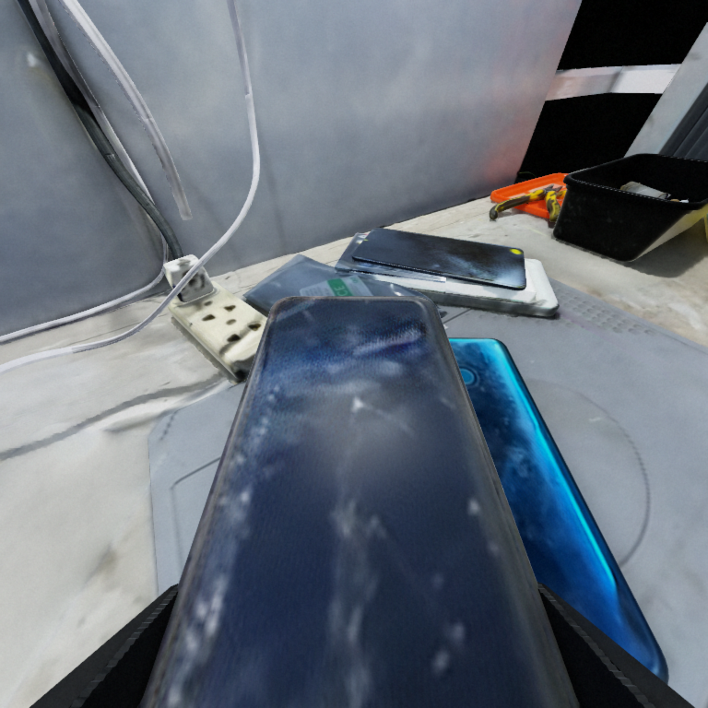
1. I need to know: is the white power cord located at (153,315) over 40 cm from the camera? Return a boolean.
False
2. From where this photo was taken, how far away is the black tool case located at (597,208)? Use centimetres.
About 26.1 cm
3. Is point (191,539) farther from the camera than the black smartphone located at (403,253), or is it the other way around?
The black smartphone located at (403,253)
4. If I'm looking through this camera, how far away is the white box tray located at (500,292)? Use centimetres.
About 21.0 cm
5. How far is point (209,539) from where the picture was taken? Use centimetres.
About 6.6 cm
